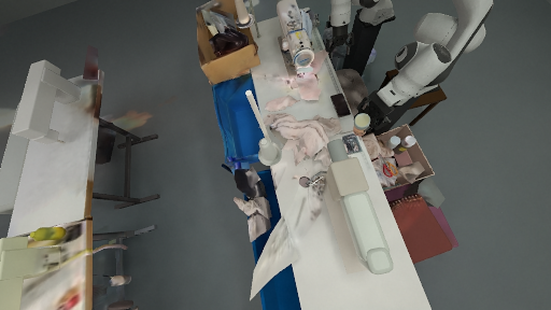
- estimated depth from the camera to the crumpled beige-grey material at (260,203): 1.15 m.
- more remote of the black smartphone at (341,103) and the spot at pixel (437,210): The spot at pixel (437,210).
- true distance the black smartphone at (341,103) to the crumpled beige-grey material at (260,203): 0.77 m.
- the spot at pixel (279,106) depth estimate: 1.22 m.
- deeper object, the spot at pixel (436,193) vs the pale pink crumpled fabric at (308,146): The spot at pixel (436,193).
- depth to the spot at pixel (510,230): 1.48 m.
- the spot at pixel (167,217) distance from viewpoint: 1.90 m.
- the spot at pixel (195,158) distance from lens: 2.07 m.
